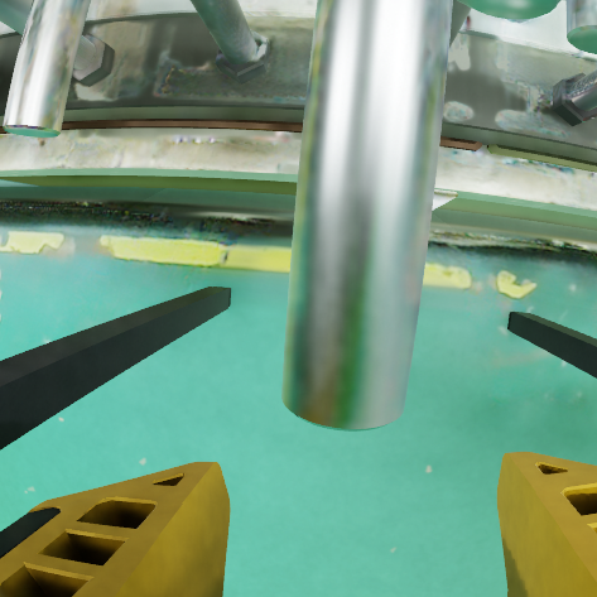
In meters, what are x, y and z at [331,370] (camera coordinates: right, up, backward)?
(0.005, -0.012, -0.082)

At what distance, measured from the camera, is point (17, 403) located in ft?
0.98

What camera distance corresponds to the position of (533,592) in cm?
6.2

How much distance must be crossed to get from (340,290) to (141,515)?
2.00 inches

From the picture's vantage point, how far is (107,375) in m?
0.45

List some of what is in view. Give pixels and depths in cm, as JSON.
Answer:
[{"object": "grey metal cylinder", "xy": [365, 273], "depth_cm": 7.8}]

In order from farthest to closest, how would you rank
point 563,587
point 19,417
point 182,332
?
point 182,332, point 19,417, point 563,587

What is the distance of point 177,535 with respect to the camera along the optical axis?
69 mm

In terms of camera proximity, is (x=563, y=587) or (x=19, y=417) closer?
(x=563, y=587)

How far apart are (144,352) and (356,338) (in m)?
0.51

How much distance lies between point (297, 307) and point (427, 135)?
1.43 inches

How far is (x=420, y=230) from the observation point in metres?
0.08

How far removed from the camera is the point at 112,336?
0.46 meters

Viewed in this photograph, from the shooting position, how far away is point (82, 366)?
0.40 metres

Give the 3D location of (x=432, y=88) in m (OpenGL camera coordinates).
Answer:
(0.021, 0.034, -0.073)

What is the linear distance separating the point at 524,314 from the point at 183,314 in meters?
0.64

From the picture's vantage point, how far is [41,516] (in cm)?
6.6

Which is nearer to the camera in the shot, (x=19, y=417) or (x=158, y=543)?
(x=158, y=543)
